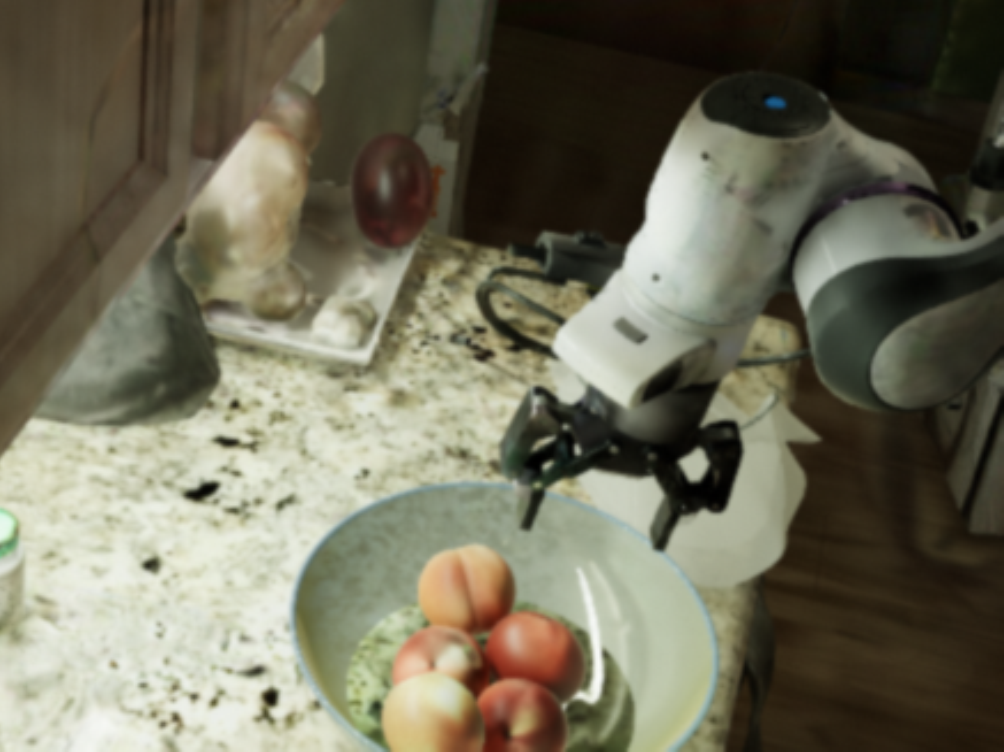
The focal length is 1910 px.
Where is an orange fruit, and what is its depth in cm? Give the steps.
Location: (446, 585)
Edge pixels: (422, 574), (514, 601)
Size in the image = sqrt((514 - 422)^2 + (601 - 574)^2) = 96 px
Physical size ≈ 6.7 cm
Distance = focal length * physical size / size in the image = 1910 * 6.7 / 96 = 133.3 cm
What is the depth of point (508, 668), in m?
1.305
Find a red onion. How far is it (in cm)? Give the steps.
Location: (400, 205)
Edge pixels: (391, 131), (391, 250)
Size in the image = 250 - 131 = 119 px
Physical size ≈ 11.0 cm
Distance = focal length * physical size / size in the image = 1910 * 11.0 / 119 = 176.6 cm
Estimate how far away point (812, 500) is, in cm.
305.3
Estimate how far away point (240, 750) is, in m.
1.292
